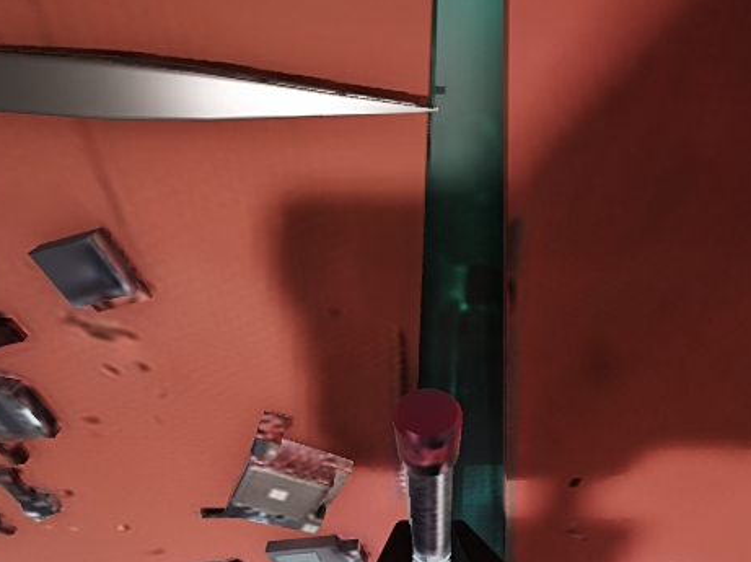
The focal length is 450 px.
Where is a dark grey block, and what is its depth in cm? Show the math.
Location: (105, 279)
Opposite edges: (62, 238), (115, 307)
Size in pixels = √((115 − 62)² + (307 − 238)²) = 87 px
Real size ≈ 1.7 cm
Distance = focal length × real size / size in pixels = 450 × 1.7 / 87 = 8.8 cm
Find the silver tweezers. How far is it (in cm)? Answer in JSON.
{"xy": [51, 72], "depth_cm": 6.7}
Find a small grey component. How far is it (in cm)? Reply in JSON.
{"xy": [8, 409], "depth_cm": 11.1}
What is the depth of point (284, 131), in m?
0.08
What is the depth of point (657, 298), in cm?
9.5
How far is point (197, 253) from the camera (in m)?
0.09
